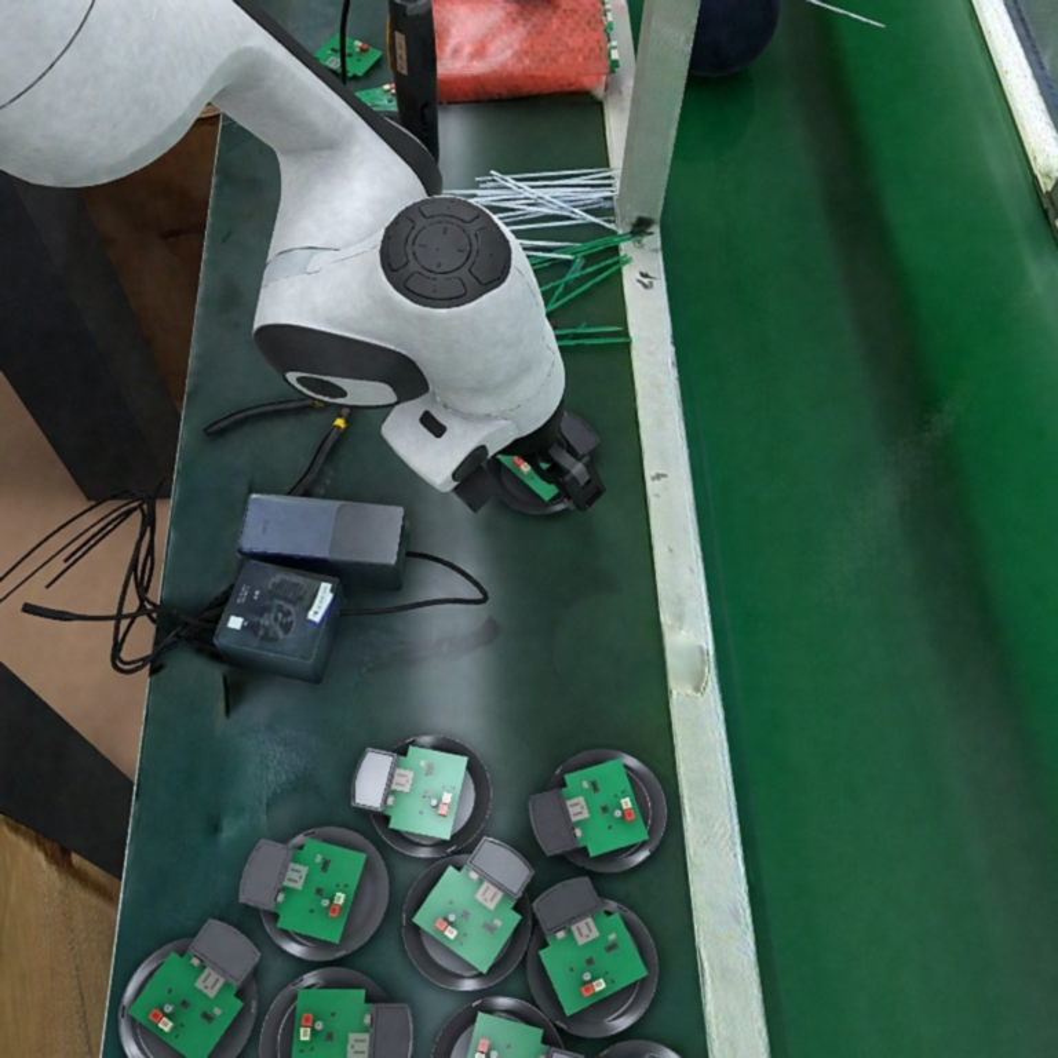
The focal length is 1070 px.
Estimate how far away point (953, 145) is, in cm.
112.9
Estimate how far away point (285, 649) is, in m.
0.783
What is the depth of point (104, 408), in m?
1.500
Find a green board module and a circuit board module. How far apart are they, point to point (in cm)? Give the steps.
Green board module: at (437, 803), depth ≈ 76.0 cm
Circuit board module: at (617, 810), depth ≈ 76.0 cm
Gap in the image plane ≈ 12.8 cm
Depth gap = 76.0 - 76.0 = 0.0 cm
Straight-line distance = √(gap in the image plane² + depth gap²) = √(12.8² + 0.0²) = 12.8 cm
